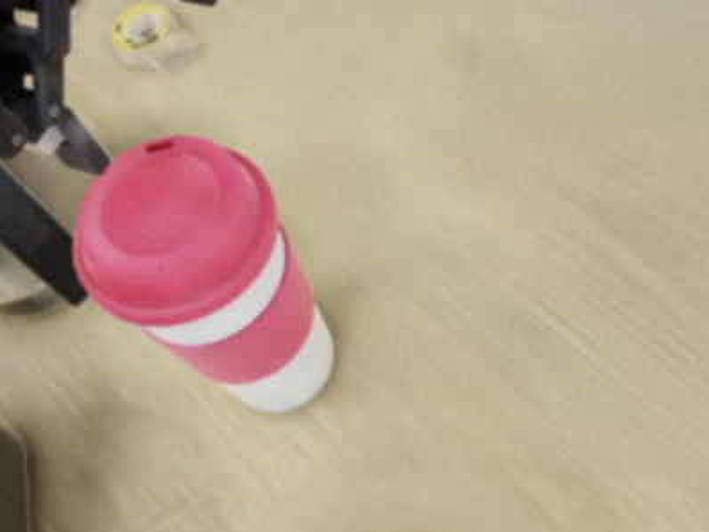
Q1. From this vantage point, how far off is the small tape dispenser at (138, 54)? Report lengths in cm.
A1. 68.0 cm

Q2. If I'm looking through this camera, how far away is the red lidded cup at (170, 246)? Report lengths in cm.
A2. 38.1 cm

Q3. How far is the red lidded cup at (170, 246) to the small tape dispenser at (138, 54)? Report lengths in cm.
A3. 34.9 cm

